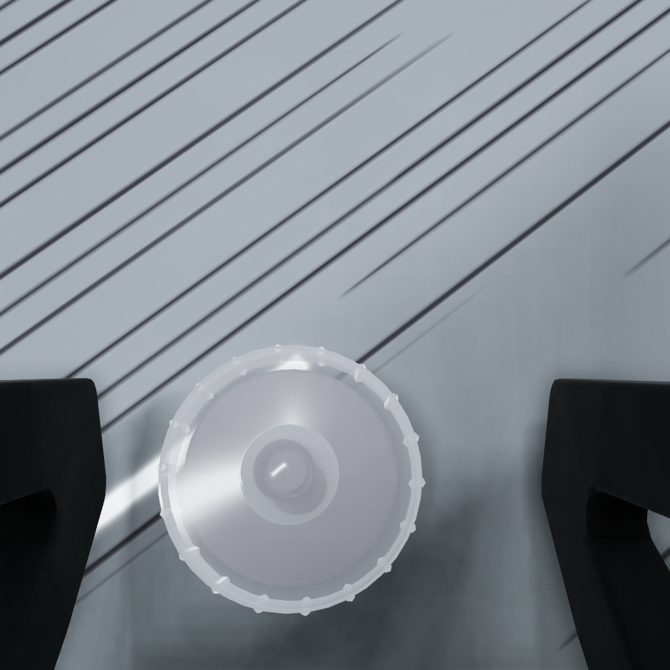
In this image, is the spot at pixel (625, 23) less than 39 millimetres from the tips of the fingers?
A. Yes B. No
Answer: B. No
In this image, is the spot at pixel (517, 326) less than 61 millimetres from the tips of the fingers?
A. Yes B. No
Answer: A. Yes
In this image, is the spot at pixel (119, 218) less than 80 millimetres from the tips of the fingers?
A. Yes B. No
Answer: A. Yes
